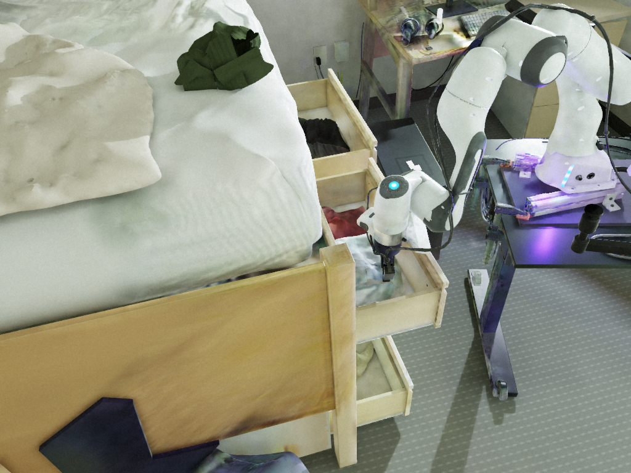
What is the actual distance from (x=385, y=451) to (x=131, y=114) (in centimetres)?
138.0

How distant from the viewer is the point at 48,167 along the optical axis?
1.034 metres

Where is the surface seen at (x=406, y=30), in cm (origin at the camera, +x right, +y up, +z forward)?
(42.4, 96.1, 242.6)

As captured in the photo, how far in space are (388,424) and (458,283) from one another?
29.71 inches

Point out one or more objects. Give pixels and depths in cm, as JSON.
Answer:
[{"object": "dark clothing", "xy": [235, 67], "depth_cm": 125.9}]

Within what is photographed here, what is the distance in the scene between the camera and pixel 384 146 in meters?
2.337

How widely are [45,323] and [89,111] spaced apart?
0.471m

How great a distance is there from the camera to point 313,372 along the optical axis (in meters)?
1.349

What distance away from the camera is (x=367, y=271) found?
146.3 cm

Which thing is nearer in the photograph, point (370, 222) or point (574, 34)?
point (574, 34)

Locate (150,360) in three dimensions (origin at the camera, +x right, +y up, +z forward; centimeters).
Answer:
(-36.4, -27.4, 115.0)

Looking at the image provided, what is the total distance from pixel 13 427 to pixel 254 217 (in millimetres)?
741

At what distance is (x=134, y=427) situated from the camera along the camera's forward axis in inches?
50.52

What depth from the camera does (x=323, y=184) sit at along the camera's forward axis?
182.1 centimetres

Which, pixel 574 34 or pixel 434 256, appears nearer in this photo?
pixel 574 34

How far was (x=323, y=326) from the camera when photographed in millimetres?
1227

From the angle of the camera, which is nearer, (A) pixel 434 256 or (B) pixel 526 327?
(B) pixel 526 327

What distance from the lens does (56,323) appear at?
1020 millimetres
